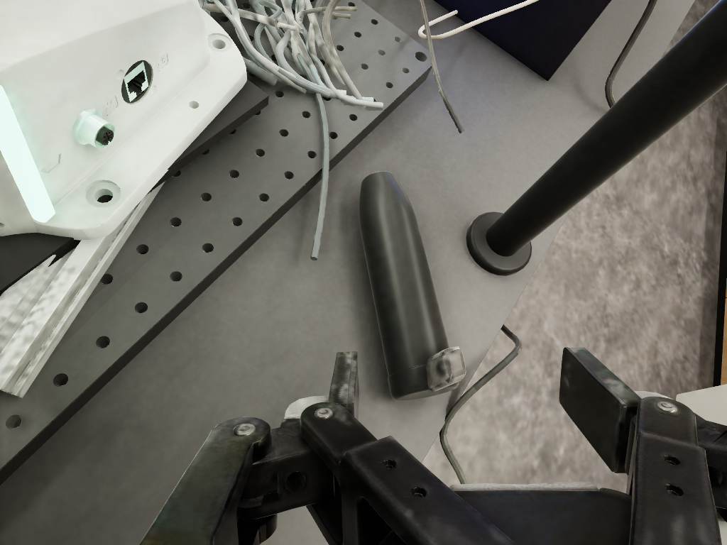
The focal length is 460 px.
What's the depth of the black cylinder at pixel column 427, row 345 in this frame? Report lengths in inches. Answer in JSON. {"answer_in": 10.3}
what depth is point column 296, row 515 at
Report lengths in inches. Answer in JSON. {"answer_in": 9.7}
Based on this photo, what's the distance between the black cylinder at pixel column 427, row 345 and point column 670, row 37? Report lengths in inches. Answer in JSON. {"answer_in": 21.3}
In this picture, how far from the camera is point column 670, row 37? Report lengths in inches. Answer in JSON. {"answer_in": 21.7}
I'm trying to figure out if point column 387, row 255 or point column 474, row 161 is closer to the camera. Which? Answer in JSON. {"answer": "point column 387, row 255"}
